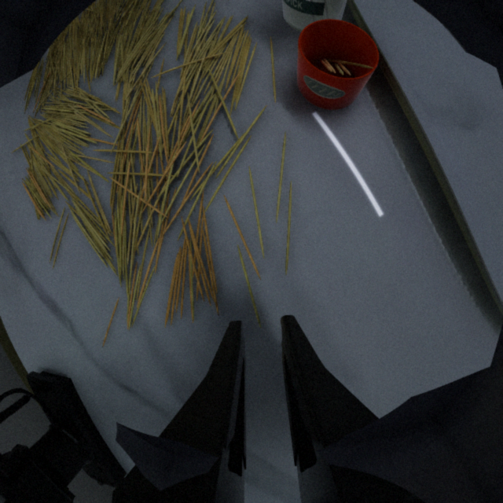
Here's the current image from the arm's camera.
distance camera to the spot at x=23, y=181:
19.0 cm
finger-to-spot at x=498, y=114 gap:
21.8 cm
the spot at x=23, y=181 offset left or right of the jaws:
Left 24.8 cm
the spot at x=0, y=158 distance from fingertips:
36.4 cm
